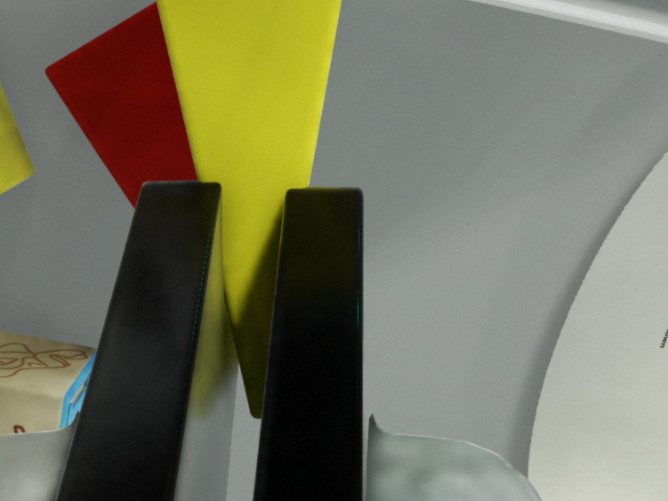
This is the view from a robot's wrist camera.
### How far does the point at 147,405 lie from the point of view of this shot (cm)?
6.4 centimetres

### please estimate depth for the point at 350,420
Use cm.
6.4 centimetres

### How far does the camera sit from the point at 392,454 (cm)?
6.5 centimetres

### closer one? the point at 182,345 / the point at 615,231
the point at 182,345

